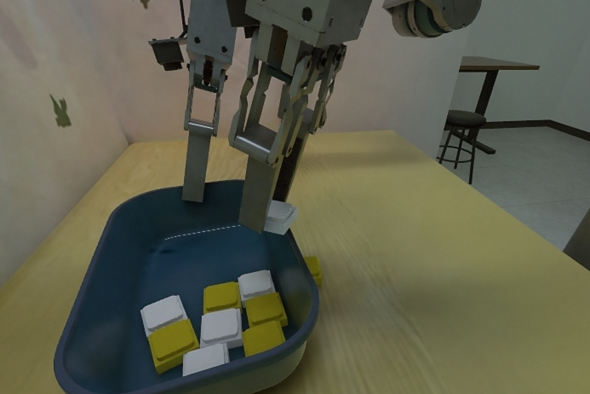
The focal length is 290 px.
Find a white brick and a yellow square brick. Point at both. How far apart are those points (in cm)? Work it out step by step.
White brick: at (212, 333), depth: about 23.0 cm
Yellow square brick: at (176, 338), depth: about 22.4 cm
Difference across the image: about 2.5 cm
Depth difference = 23.0 - 22.4 = 0.6 cm
Total distance = sqrt(difference across the image^2 + depth difference^2) = sqrt(2.5^2 + 0.6^2) = 2.6 cm
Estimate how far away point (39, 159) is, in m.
0.345
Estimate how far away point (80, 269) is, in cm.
30.8
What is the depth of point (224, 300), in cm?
25.7
